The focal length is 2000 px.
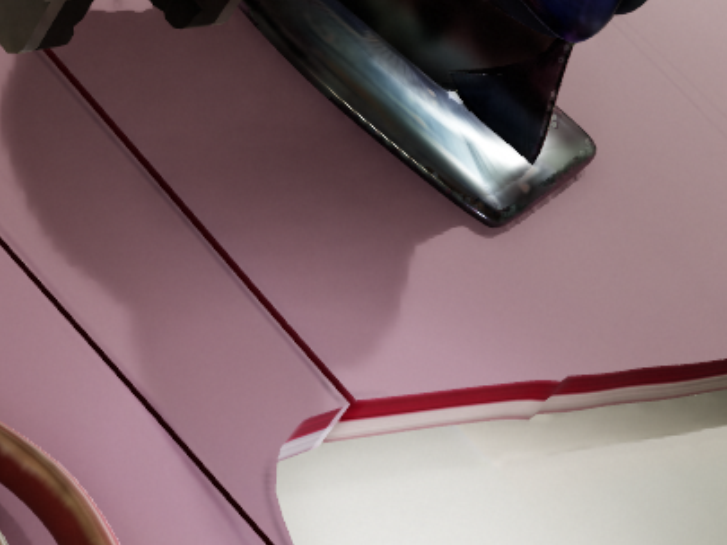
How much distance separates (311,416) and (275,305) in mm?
32

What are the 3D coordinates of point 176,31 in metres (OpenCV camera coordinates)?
(-0.058, -0.075, 0.617)

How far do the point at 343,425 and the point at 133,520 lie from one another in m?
0.098

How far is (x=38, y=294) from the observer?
49.1cm

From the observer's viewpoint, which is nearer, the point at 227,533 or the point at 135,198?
the point at 227,533

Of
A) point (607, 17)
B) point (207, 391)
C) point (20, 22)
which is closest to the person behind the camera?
point (20, 22)

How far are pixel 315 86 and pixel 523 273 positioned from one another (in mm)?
89

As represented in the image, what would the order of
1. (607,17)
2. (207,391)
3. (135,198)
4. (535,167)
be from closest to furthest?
(207,391) → (135,198) → (607,17) → (535,167)

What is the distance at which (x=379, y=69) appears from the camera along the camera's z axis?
64.8 cm

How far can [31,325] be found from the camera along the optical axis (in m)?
0.481

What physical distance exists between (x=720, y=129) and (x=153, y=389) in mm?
364

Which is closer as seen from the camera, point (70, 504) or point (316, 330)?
point (70, 504)

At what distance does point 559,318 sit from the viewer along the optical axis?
0.614 m

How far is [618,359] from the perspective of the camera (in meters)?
0.615

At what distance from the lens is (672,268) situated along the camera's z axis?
678mm

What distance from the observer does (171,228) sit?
0.542m

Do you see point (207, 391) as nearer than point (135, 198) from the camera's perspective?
Yes

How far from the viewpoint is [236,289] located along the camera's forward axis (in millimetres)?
538

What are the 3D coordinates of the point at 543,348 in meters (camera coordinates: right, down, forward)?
(0.053, 0.023, 0.597)

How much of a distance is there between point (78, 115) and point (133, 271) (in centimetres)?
6.1

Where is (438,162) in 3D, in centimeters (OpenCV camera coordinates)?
(2.4, -3.5, 63.1)

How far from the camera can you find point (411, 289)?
1.913 feet

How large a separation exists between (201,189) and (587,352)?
0.431ft
